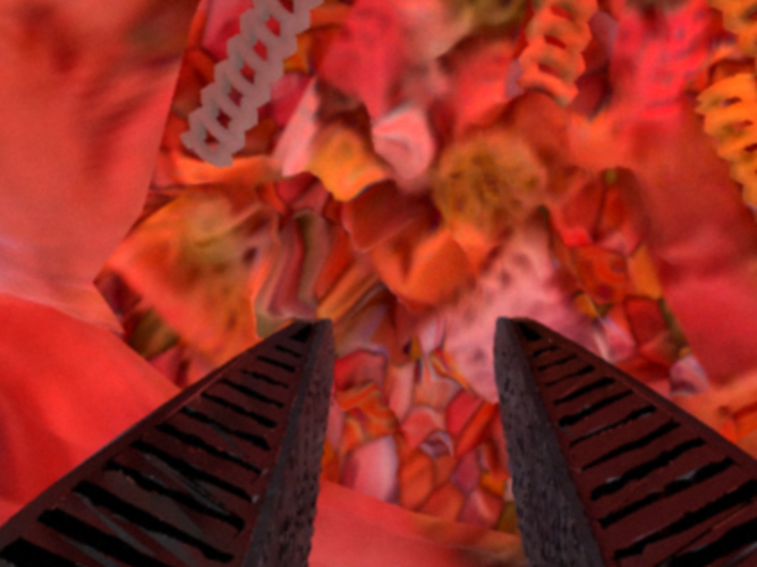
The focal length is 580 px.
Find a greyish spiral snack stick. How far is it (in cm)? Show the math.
Position in the image: (195, 133)
Opposite edges: (239, 31), (289, 57)
Size in pixels = sqrt((289 - 239)^2 + (57 - 31)^2) = 56 px
Real size: about 1.2 cm
Depth = focal length * real size / size in pixels = 580 * 1.2 / 56 = 12.4 cm
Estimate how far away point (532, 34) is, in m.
0.12
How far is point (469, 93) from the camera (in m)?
0.13
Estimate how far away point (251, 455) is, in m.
0.06
